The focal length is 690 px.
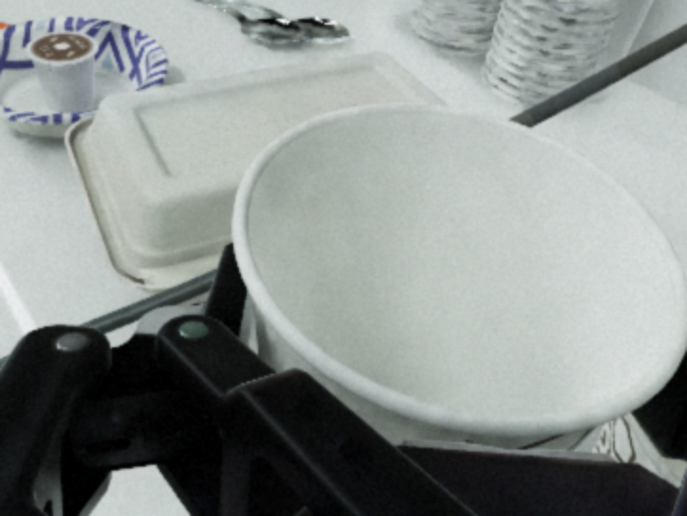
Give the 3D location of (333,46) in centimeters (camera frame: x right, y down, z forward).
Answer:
(-1.0, -19.2, 61.5)

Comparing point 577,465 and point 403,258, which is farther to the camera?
point 403,258

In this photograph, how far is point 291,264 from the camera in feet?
0.57

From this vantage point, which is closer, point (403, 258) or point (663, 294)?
point (663, 294)

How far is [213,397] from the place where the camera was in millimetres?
98

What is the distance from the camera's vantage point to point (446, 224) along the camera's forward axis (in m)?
0.18

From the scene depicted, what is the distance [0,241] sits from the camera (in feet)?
1.29

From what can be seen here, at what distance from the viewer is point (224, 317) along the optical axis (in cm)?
12.2

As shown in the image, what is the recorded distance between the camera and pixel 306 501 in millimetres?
82

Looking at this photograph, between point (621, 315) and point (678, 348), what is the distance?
0.03 meters

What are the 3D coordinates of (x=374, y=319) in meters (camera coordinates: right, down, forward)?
(0.009, 0.018, 0.208)

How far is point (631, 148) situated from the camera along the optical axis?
1.793 feet

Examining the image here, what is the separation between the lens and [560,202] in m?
0.17

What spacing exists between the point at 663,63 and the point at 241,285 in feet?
1.90

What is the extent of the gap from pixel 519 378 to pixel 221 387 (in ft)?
0.37

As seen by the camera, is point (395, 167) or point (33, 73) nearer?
point (395, 167)

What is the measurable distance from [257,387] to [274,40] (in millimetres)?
549
